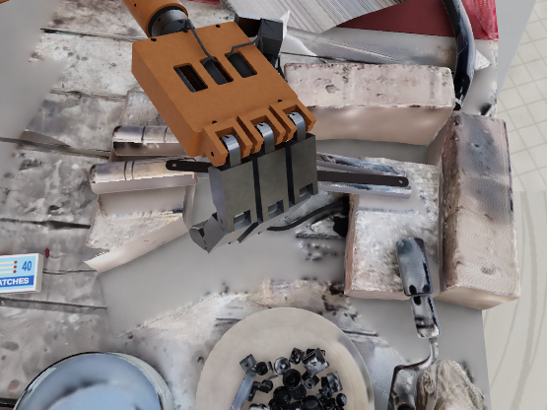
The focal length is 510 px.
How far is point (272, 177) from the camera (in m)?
0.47
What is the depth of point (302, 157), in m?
0.48
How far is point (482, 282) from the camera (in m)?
0.57
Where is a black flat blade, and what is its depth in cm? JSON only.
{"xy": [357, 177], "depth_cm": 63.0}
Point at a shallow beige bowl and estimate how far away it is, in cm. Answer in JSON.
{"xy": [270, 324], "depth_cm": 62.6}
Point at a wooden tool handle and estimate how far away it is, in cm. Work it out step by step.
Pixel: (142, 174)
Opposite edges: (147, 159), (149, 189)
Size in the image = sqrt((149 - 147)**2 + (189 - 159)**2) = 30 px
Actual size ~ 3.6 cm
Distance = focal length * actual size / size in the image = 510 * 3.6 / 30 = 61.2 cm
